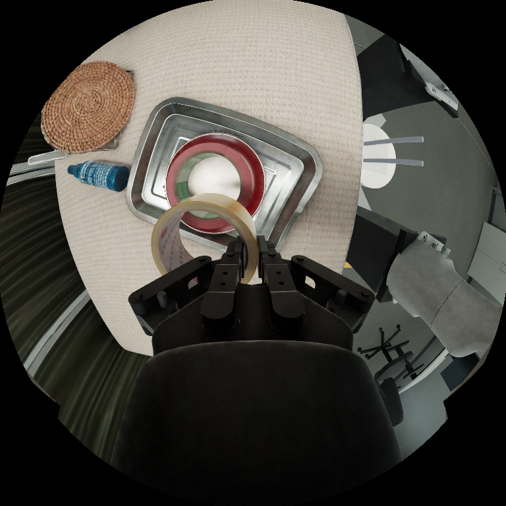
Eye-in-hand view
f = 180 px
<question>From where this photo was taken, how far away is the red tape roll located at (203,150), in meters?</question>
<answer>Around 0.165 m</answer>
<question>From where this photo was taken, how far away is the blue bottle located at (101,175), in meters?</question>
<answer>Around 0.172 m</answer>
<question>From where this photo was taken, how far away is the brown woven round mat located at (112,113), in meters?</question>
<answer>Around 0.142 m</answer>
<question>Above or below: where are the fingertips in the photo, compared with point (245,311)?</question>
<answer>Above</answer>
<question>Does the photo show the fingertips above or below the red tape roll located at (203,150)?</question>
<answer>Below</answer>
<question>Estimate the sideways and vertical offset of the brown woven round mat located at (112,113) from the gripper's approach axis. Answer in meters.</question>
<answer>0.204 m left, 0.188 m up</answer>
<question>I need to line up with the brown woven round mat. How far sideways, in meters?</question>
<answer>0.204 m left</answer>
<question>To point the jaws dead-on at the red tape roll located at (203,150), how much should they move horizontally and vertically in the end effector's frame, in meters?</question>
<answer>0.051 m left, 0.093 m up</answer>
